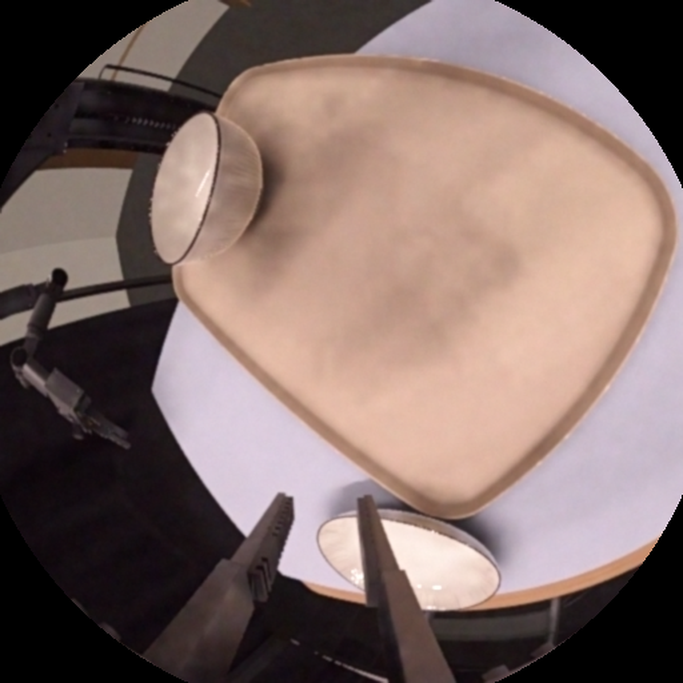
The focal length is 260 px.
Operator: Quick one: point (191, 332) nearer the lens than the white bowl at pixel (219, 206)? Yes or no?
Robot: No.
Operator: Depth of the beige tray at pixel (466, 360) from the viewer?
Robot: Roughly 13.0 cm.
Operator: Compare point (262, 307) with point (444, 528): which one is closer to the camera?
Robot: Point (444, 528).
